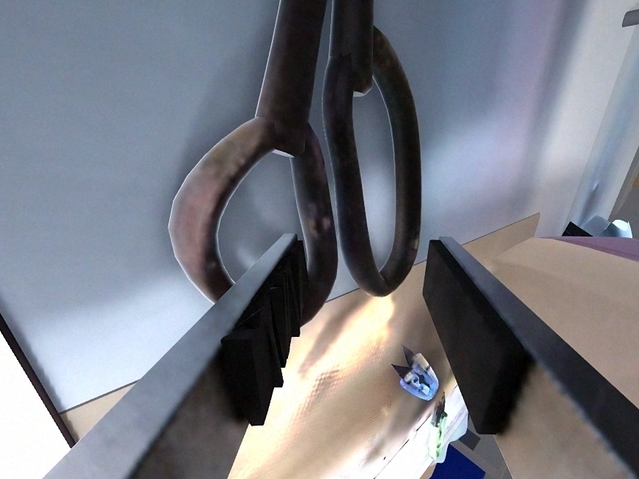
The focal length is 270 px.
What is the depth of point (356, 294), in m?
0.12
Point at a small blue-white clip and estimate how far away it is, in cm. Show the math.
Position in the image: (421, 367)
Opposite edges: (407, 390), (424, 357)
Apparent size = √((424 − 407)² + (390 − 357)²) = 37 px
Real size ≈ 2.5 cm
Distance = focal length × real size ÷ apparent size = 270 × 2.5 ÷ 37 = 18.2 cm
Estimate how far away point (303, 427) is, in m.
0.13
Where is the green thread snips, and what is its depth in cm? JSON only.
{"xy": [438, 425], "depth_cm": 27.0}
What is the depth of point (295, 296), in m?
0.07
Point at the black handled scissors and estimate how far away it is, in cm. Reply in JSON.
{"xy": [368, 51], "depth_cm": 7.4}
